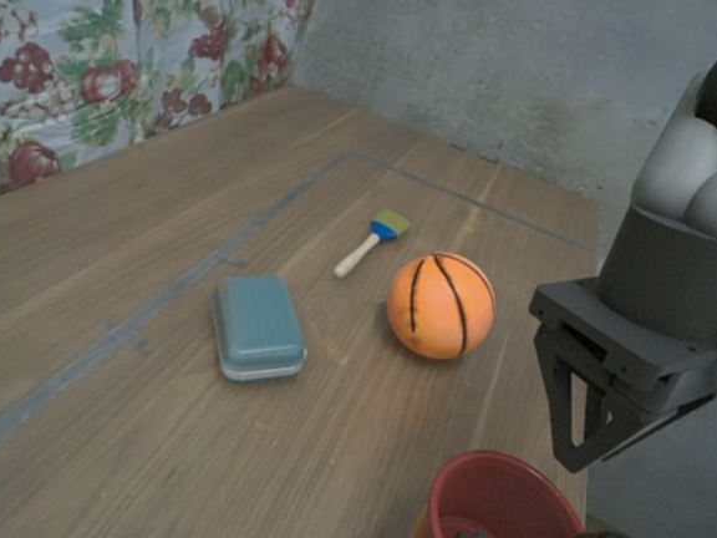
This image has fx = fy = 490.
is the teal case @ 254,315 further away than 20 cm from cam
1: Yes
2: No
1

Could you figure out which of point 355,37 and the orange ball @ 457,305 is farther away?
1: the orange ball @ 457,305
2: point 355,37
2

How far away from the viewer does point 91,54 sit?
1: 63.0 cm
2: 35.3 cm
3: 112.5 cm
1

Give the depth of point 438,19 relative to the camera.
1: 98.6 cm
2: 24.8 cm
3: 49.5 cm
4: 196.7 cm
1

How far is point 558,442 from me, looking through this camera?
1: 17.1 cm
2: 27.4 cm
3: 10.7 cm
2

Report the depth value at point 615,16.
1: 168.4 cm
2: 87.0 cm
2

How far back from the lens is point 463,222?
1: 127.6 cm
2: 82.9 cm
3: 53.9 cm
2

